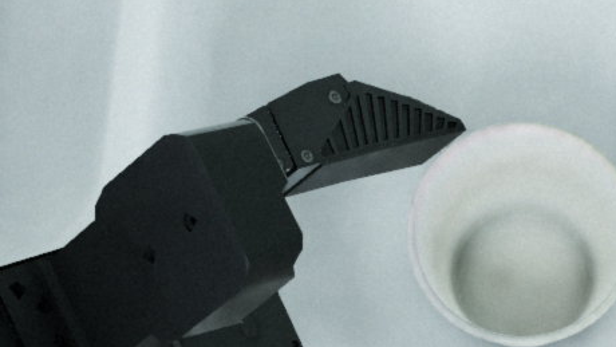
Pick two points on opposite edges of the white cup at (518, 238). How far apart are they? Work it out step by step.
Real size: about 7.4 cm
Edges: (471, 334), (572, 132)
Apparent size = sqrt((572 - 471)^2 + (334 - 132)^2) = 226 px
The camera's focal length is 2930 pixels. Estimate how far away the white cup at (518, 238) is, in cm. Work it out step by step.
Distance = focal length * real size / apparent size = 2930 * 7.4 / 226 = 95.9 cm
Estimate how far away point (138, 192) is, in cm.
80.2
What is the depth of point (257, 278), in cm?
78.5
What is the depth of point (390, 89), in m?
1.05
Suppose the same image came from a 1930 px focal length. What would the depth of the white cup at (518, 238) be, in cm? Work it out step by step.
Distance = focal length * real size / apparent size = 1930 * 7.4 / 226 = 63.2 cm
